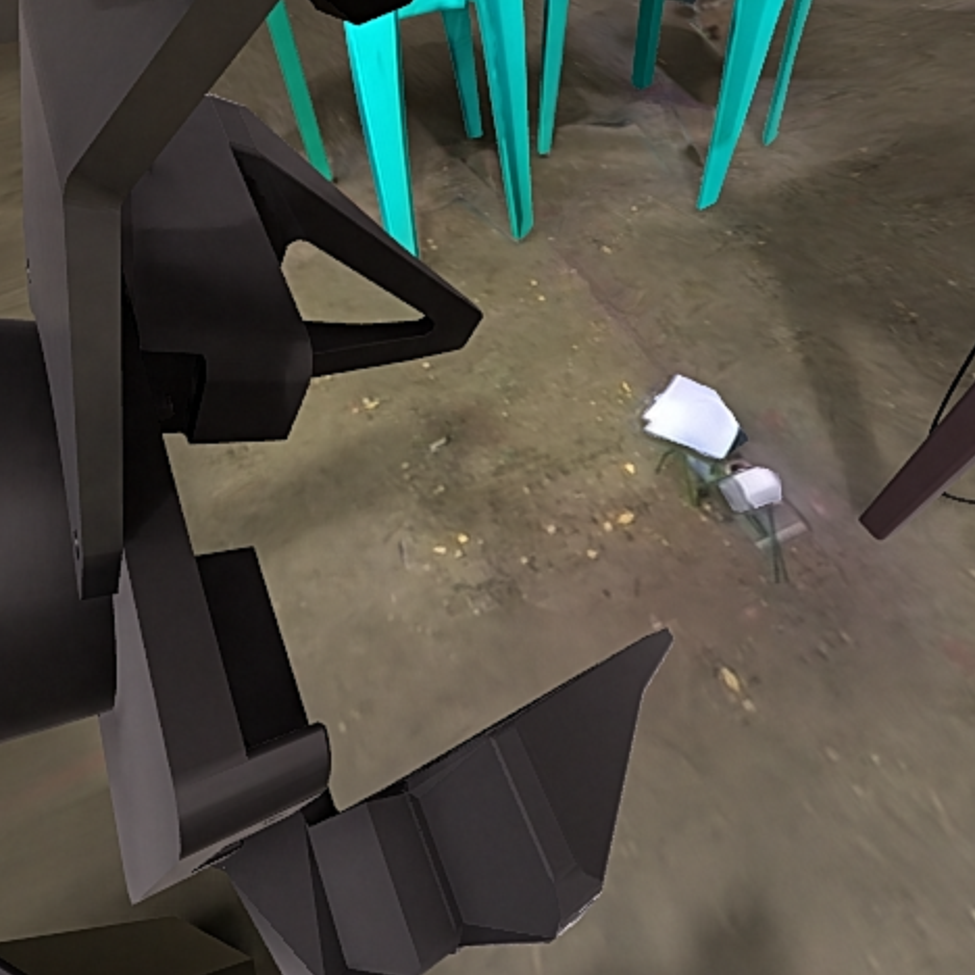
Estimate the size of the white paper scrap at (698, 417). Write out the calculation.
True span ≈ 14.0 cm
Opposite edges: (652, 400), (747, 435)
Apparent span = sqrt((747 - 652)^2 + (435 - 400)^2) = 101 px
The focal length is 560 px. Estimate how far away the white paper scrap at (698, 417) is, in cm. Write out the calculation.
Depth = focal length * true span / apparent span = 560 * 14.0 / 101 = 77.6 cm
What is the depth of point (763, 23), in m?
0.862
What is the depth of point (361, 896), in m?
0.075
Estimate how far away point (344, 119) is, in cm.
143.3
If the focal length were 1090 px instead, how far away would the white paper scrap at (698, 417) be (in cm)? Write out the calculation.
Depth = focal length * true span / apparent span = 1090 * 14.0 / 101 = 151.1 cm
